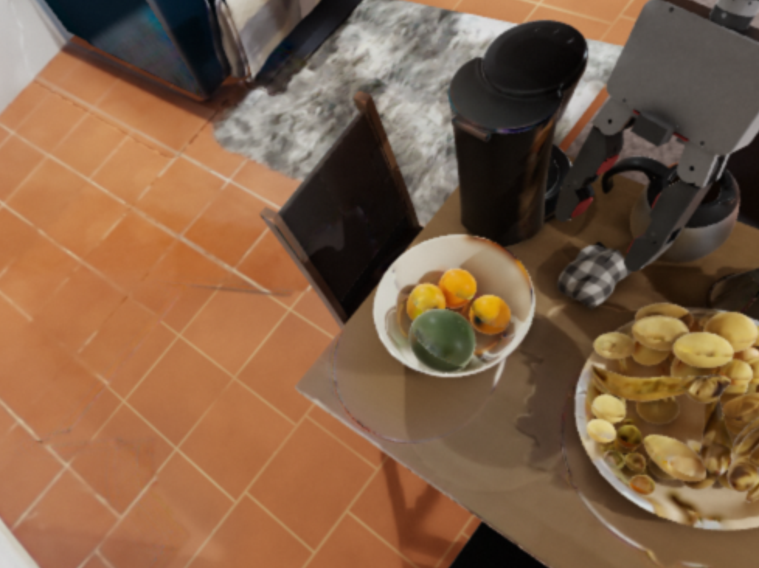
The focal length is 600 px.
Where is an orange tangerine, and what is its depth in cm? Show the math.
Position in the image: (494, 314)
Opposite edges: (470, 314), (510, 314)
Span in the image = 510 - 470 = 40 px
Real span: about 6.1 cm
Depth = focal length * real span / span in the image = 600 * 6.1 / 40 = 91.5 cm
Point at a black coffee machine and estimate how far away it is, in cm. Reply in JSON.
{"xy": [503, 176], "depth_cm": 90.0}
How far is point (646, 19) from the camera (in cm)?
70.3
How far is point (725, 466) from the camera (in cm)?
76.3
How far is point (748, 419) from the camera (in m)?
0.770
